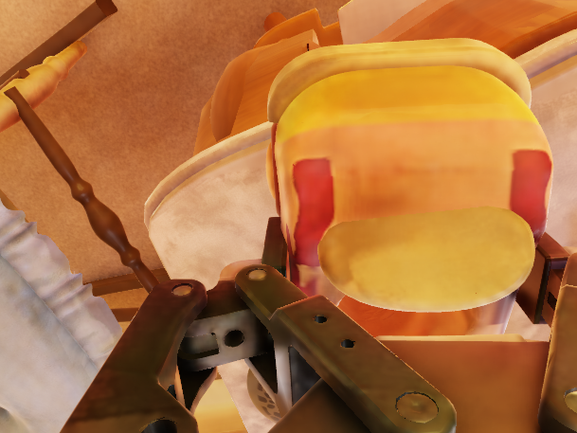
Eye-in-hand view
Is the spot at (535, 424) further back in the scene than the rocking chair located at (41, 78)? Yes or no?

No

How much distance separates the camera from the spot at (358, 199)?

12.4 centimeters

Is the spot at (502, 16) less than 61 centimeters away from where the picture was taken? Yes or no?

Yes

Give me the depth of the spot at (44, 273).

40.9 centimeters

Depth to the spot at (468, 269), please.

12.5 centimeters

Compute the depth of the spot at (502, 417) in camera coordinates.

7.8 centimeters

